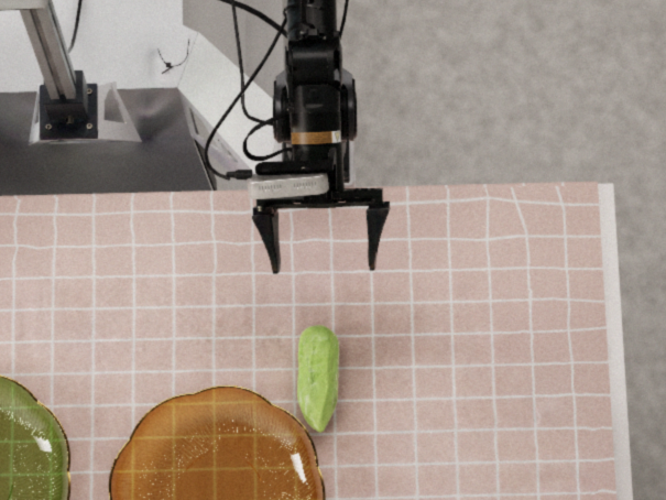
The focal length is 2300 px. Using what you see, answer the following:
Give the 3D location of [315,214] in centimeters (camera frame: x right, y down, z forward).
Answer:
(-2.1, -4.3, 278.0)

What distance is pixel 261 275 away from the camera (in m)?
2.760

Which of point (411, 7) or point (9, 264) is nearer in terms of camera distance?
point (9, 264)

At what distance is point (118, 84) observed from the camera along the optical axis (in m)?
2.930

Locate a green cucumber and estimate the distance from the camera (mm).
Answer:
(312, 389), 2678 mm

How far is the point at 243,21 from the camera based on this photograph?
3.470 m

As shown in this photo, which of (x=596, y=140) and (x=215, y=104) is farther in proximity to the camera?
(x=596, y=140)

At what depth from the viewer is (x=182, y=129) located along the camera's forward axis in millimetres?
3001

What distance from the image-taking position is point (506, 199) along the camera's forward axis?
278.5 centimetres

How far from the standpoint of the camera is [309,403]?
2677 millimetres

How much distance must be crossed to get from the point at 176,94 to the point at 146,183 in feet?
0.715

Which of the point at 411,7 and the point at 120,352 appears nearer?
the point at 120,352

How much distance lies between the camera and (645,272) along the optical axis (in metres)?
3.537

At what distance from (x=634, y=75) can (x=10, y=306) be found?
50.16 inches

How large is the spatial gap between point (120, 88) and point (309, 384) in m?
0.502

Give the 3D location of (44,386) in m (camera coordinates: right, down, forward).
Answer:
(-0.341, 0.161, 2.720)

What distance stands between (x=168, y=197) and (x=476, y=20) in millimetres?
1008

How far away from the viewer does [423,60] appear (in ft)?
11.910
